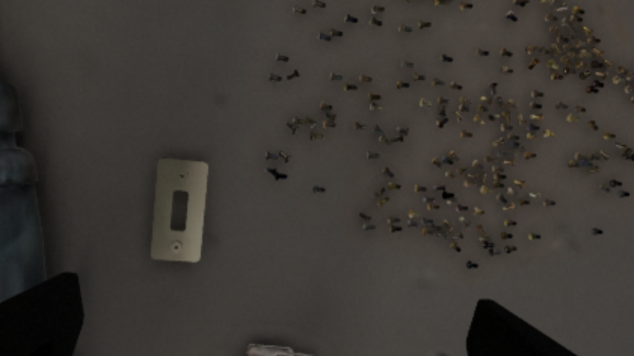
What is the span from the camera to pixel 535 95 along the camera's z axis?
25.1 centimetres

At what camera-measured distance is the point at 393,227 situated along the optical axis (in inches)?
9.75

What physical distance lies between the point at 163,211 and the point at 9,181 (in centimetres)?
6.3

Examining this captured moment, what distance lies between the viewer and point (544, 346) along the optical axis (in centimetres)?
9.1

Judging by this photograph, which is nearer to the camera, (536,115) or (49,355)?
(49,355)

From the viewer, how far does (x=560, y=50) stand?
0.819 feet

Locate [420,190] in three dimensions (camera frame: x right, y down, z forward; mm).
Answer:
(50, 6, 248)

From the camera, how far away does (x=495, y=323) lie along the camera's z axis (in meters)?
0.105

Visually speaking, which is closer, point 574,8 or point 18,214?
point 18,214

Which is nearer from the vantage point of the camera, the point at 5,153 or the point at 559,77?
the point at 5,153

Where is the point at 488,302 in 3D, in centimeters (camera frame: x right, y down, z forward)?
(3.7, 2.7, 11.1)

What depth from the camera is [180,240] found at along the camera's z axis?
0.754 ft

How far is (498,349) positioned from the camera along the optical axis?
10.3 cm

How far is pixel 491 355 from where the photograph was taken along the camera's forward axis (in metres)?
0.106

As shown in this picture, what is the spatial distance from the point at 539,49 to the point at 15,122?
9.39 inches

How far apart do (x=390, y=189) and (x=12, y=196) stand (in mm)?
164

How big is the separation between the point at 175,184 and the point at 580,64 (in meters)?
0.203
